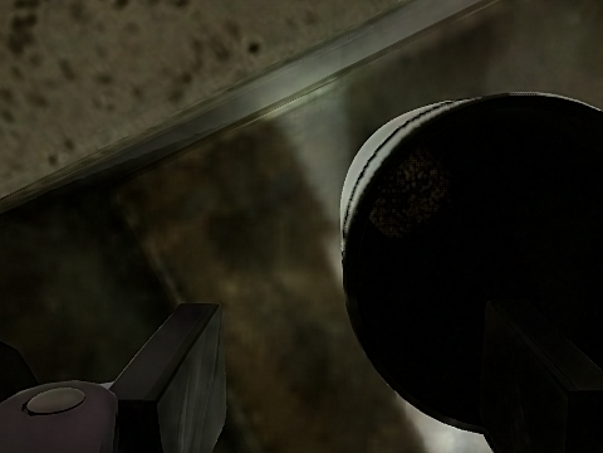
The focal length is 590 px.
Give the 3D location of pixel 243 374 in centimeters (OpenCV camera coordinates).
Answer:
(-3.2, 8.0, 32.2)

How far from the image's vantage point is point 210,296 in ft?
1.036

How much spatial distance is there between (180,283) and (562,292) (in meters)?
0.195

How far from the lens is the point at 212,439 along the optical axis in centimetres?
9.4

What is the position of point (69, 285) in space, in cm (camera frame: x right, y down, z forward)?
(-8.9, 2.2, 23.1)

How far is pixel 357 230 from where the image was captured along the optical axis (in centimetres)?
14.2

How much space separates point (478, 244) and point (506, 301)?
6.74 inches

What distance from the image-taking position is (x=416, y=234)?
0.299 meters

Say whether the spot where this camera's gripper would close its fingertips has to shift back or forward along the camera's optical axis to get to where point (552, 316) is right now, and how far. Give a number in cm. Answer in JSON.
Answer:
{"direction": "forward", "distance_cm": 8.4}

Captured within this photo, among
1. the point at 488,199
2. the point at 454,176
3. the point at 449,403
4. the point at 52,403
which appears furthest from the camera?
the point at 454,176

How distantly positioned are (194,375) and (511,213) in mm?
189

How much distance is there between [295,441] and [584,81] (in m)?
0.247

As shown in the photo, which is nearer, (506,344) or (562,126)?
(506,344)

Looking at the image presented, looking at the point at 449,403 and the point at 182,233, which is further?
the point at 182,233

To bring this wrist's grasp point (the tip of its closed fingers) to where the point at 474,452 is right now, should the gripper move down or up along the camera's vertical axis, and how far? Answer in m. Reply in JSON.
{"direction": "down", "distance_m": 0.105}

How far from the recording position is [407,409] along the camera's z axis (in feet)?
1.067

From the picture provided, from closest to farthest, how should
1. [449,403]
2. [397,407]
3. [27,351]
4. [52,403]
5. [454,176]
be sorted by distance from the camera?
[52,403], [449,403], [27,351], [454,176], [397,407]

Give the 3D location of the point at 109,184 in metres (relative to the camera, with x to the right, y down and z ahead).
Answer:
(-0.093, -0.021, 0.293)

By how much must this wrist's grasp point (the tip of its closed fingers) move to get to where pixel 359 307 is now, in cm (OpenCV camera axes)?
(0.5, -0.2, 4.1)

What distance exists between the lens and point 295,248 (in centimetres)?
31.1

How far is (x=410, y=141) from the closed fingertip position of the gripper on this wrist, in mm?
57

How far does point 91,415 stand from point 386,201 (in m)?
0.250

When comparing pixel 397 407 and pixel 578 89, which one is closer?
pixel 578 89

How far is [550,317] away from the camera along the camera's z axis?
0.189 metres

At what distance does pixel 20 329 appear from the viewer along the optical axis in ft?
0.625

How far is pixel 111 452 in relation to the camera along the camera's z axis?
5.1 cm

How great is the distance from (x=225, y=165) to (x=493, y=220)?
0.446 feet
